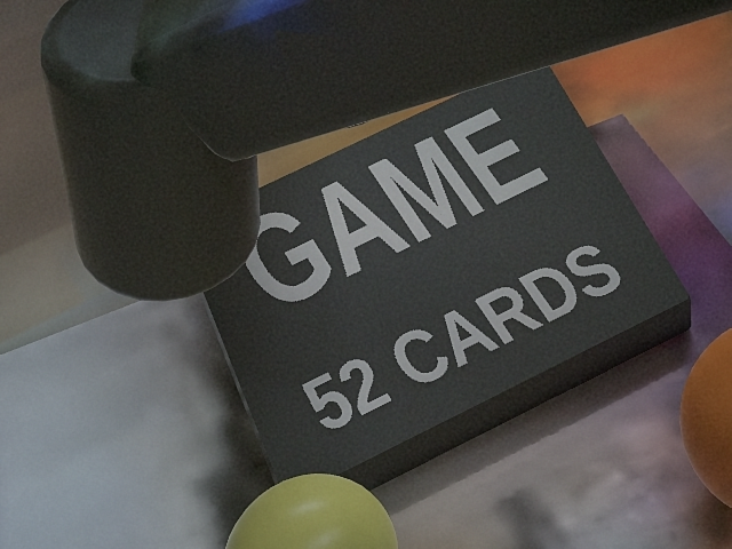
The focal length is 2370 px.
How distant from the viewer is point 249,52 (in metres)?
0.517

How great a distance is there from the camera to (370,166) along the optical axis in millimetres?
726

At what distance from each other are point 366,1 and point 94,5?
3.54 inches

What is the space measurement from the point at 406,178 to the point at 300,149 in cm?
5.1

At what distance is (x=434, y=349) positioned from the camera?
67.8 centimetres

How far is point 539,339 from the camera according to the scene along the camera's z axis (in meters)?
0.675

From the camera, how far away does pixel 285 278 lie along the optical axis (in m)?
0.702

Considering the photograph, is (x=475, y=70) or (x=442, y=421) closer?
(x=475, y=70)

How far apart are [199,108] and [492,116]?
0.209 meters

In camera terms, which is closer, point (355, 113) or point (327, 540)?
point (355, 113)

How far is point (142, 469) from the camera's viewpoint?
0.682m

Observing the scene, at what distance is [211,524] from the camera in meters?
0.666

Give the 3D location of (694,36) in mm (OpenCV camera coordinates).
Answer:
(107, -77, 769)

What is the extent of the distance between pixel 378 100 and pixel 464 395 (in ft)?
0.537

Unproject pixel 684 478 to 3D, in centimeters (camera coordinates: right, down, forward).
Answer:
(8.8, 5.6, 65.6)

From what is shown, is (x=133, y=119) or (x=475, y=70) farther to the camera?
(x=133, y=119)

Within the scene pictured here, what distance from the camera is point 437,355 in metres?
0.676

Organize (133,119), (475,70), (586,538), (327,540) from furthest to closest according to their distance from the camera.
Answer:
(586,538) → (327,540) → (133,119) → (475,70)

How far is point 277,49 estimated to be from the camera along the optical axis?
1.685 ft

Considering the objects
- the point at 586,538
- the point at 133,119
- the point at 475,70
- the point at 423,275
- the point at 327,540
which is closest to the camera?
the point at 475,70

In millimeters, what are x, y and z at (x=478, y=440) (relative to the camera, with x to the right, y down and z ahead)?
(32, 47, 673)

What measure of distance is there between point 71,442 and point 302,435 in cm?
7.3
